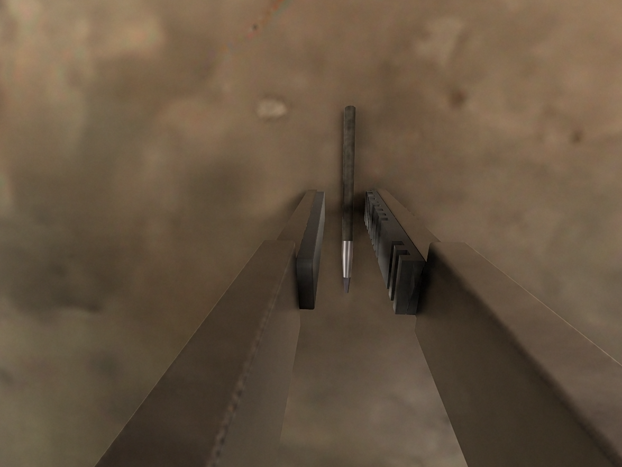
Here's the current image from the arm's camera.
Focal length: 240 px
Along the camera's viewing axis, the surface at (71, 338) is 11.7 cm out.
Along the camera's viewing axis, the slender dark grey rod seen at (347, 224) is 9.3 cm out.
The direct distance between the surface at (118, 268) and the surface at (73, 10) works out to 11.6 cm.
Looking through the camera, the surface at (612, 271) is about 9.0 cm away.
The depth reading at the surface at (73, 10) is 10.0 cm.
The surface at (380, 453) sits 10.6 cm from the camera.
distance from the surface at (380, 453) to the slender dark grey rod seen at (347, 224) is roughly 10.2 cm
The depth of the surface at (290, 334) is 3.8 cm.
